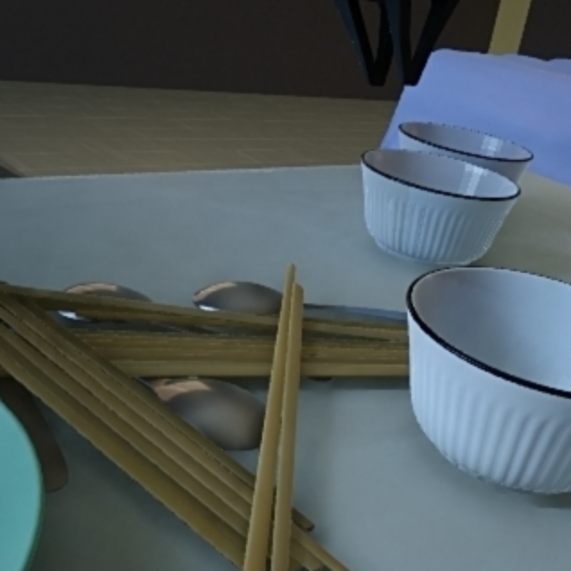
- farther item, the wooden chopstick located at (51, 324) vs the white bowl located at (421, 200): white bowl
- farther item, the spot at (435, 236) vs the spot at (257, 404): spot at (435, 236)
- farther item, the spot at (286, 448) vs the spot at (300, 358): spot at (300, 358)
